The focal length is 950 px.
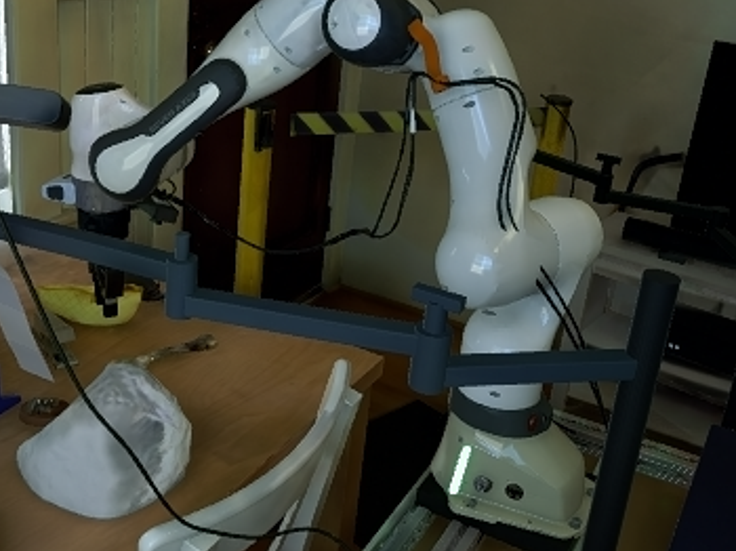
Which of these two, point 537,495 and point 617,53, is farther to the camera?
point 617,53

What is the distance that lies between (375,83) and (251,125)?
4.306 ft

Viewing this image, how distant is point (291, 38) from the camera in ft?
3.924

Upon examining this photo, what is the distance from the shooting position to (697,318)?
2.724 m

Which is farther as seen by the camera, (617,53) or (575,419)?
(617,53)

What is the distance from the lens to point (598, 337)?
2.705 metres

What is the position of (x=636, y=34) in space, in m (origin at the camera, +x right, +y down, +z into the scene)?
(0.793, -0.712, 2.785)

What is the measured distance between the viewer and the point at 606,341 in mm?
2686

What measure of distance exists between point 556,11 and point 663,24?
324 mm

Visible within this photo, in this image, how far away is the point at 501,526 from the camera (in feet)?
3.956

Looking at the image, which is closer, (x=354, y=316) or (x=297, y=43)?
(x=354, y=316)

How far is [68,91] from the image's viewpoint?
2098 millimetres

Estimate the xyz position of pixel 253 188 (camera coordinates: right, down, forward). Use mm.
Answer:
(-251, -191, 2074)

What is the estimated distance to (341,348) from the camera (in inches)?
65.42

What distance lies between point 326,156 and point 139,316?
1676mm

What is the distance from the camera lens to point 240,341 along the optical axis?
5.402 ft

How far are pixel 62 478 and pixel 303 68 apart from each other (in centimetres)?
61.5
